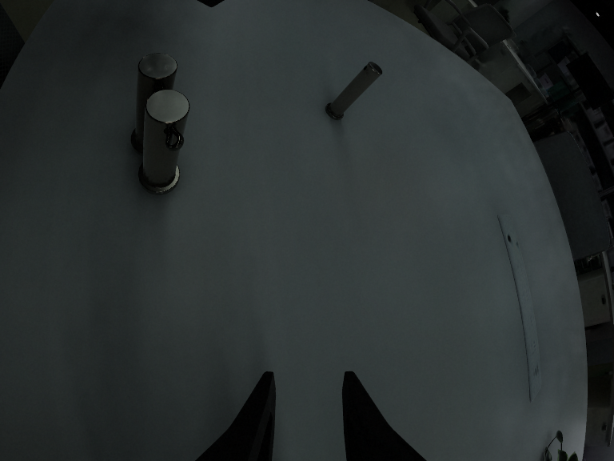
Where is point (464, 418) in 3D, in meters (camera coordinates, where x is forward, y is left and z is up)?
(0.223, -0.159, -0.191)

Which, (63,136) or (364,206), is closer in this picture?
(63,136)

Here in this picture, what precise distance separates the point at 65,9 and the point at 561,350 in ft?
3.13

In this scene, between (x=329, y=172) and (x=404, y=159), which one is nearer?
(x=329, y=172)

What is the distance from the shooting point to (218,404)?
13.8 cm

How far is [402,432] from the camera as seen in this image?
186 millimetres

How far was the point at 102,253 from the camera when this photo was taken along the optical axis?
133 mm

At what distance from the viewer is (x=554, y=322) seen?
422 millimetres

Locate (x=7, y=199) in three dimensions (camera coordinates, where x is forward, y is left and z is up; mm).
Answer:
(107, 178, 18)

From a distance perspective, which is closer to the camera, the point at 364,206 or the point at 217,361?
the point at 217,361

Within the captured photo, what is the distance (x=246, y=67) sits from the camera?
0.743 feet

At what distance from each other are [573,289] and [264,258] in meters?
0.91

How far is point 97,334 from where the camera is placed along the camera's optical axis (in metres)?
0.12

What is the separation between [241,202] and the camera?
18.5 centimetres

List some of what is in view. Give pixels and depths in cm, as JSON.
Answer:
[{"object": "large cotter pin", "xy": [172, 148], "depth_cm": 11.0}, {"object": "green plant", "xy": [547, 456], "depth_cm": 29.2}]

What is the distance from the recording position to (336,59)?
11.72 inches

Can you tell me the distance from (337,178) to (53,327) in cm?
22.3
